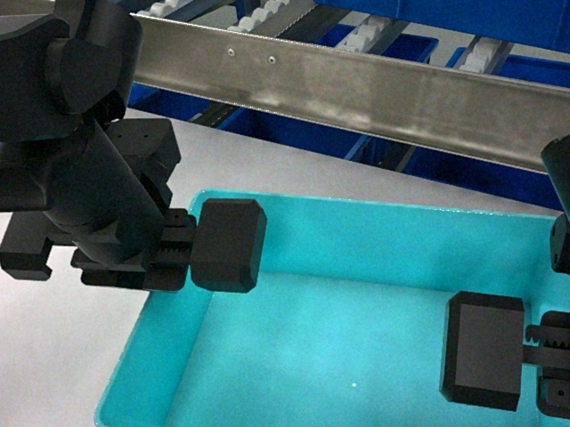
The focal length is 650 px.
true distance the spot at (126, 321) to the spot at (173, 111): 1126 mm
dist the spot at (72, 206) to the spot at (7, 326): 384 mm
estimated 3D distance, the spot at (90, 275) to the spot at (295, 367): 185 mm
